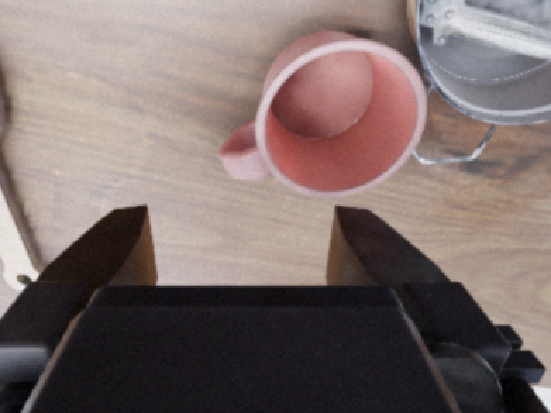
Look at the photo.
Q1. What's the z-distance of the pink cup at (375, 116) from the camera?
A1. 16.0 centimetres, roughly.

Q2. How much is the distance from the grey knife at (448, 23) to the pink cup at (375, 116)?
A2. That's roughly 4.2 centimetres.

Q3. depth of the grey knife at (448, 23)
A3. Somewhere near 14.2 centimetres.

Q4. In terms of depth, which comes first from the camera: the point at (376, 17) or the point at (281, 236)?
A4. That's the point at (376, 17).

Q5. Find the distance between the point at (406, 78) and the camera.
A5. 12.3 centimetres.

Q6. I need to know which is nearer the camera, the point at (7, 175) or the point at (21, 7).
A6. The point at (21, 7).

